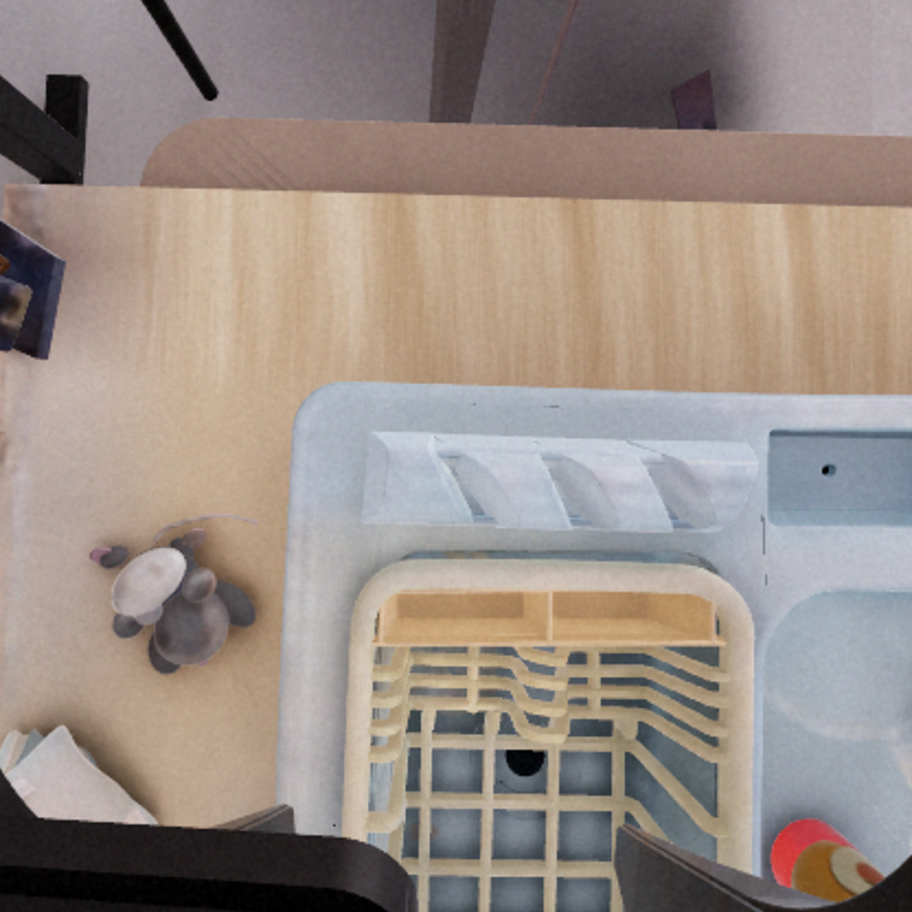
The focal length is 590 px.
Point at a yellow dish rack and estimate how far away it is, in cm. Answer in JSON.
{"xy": [636, 597], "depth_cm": 23.5}
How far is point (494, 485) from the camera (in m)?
0.184
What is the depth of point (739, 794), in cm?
18.9
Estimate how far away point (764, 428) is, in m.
0.204
